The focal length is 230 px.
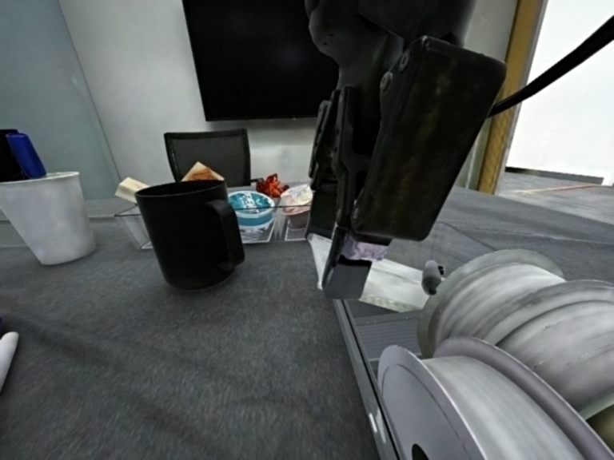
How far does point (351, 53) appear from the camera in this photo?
0.119 metres

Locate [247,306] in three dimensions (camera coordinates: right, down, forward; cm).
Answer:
(-5.5, 7.1, 21.6)

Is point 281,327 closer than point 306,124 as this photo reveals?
Yes

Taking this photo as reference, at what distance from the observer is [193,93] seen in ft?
5.414

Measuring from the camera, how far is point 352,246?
0.099 m

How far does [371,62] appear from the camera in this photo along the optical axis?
0.318ft

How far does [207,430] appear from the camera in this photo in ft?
0.403

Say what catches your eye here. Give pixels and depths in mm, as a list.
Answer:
- black mug [187, 224]: 207 mm
- white cup [57, 208]: 300 mm

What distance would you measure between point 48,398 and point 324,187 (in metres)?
0.224

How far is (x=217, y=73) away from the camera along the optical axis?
4.970ft

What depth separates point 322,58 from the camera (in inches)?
62.67

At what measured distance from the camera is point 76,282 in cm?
27.2

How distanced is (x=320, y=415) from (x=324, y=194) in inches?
5.45

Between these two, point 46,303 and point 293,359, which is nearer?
point 293,359

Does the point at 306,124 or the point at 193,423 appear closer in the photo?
the point at 193,423

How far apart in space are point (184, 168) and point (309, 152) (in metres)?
0.987

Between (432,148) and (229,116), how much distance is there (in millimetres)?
1817

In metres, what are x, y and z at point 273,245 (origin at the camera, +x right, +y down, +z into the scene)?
(-0.049, 0.022, 0.333)
